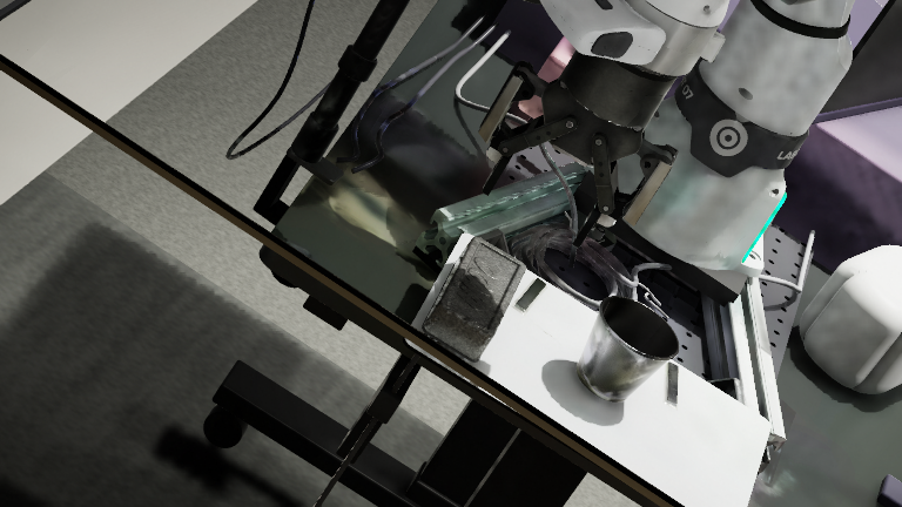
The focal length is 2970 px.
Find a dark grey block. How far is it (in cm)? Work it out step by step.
Pixel: (477, 289)
Endpoints: (444, 282), (503, 314)
Span in the image = sqrt((503 - 444)^2 + (314 - 282)^2) = 67 px
True span: about 5.4 cm
Distance = focal length * true span / span in the image = 2970 * 5.4 / 67 = 239.4 cm
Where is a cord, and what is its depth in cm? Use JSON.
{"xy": [383, 128], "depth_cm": 261.3}
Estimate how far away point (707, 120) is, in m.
2.56
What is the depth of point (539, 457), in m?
2.59
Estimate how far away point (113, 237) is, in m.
3.80
